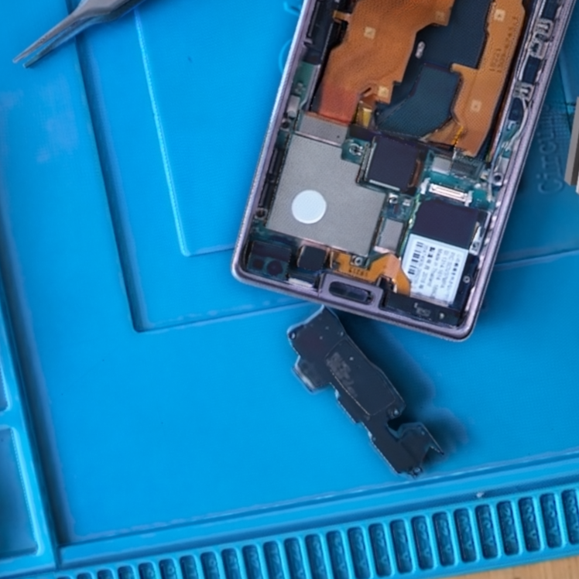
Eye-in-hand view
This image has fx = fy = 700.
Going straight from the black speaker assembly at pixel column 313, row 338 to the spot at pixel column 574, row 52 covers 11 cm.
The actual distance between the spot at pixel column 397, row 87 and the spot at pixel column 577, row 474 is close to 13 cm.
The spot at pixel column 222, row 36 has a depth from the camera of 20 cm.
